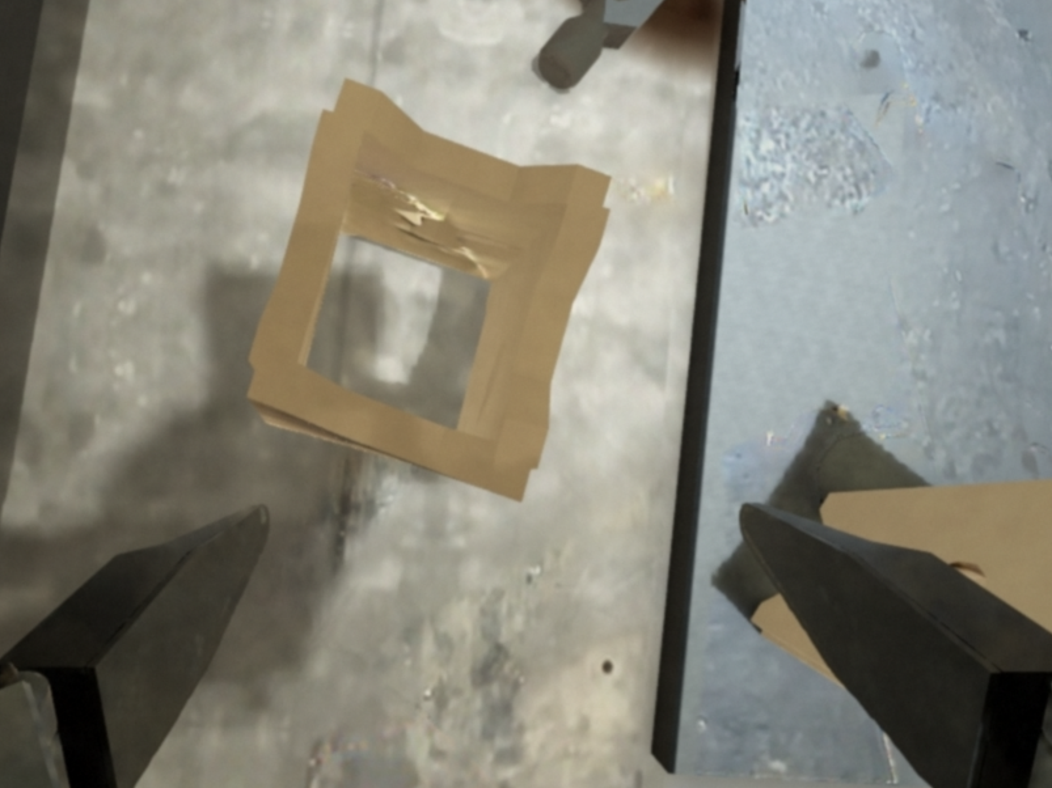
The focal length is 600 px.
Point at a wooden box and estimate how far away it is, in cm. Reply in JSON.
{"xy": [443, 198], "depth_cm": 18.9}
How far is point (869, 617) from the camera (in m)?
0.085
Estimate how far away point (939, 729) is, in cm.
7.3
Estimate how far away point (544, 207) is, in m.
0.166
